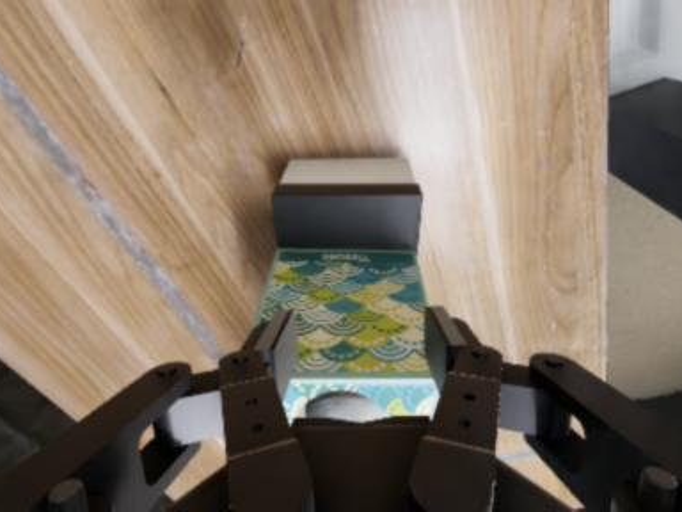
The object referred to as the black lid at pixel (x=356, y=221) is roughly four inches long.
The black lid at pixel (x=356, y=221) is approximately two inches in width.
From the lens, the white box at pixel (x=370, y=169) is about thirteen inches away.
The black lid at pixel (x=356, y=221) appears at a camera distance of twelve inches.
